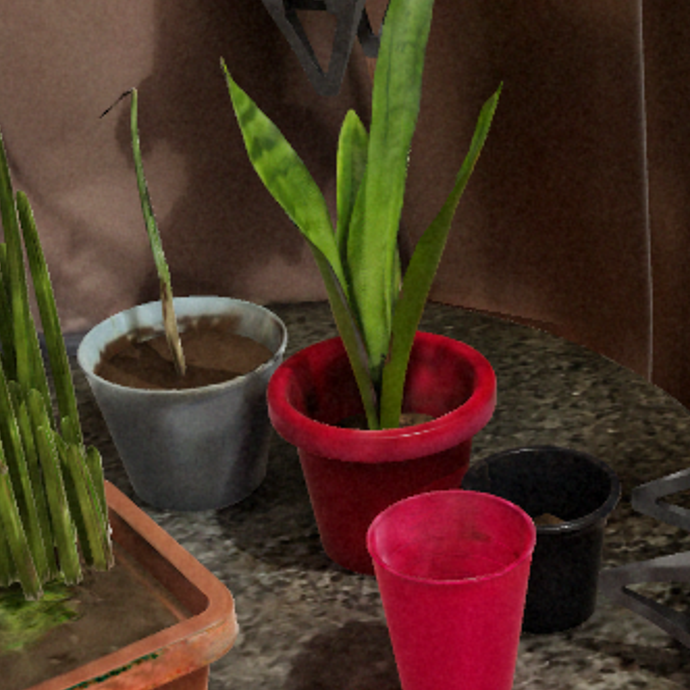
Tell me how far into the scene the sprout @ (158, 256) sits, measured from the camera.
46.4 in or so.
In this image, is the green snake plant @ (370, 287) over 20 in away from the camera?
yep
Give me the depth of the point at (144, 343).
About 49.1 in from the camera.
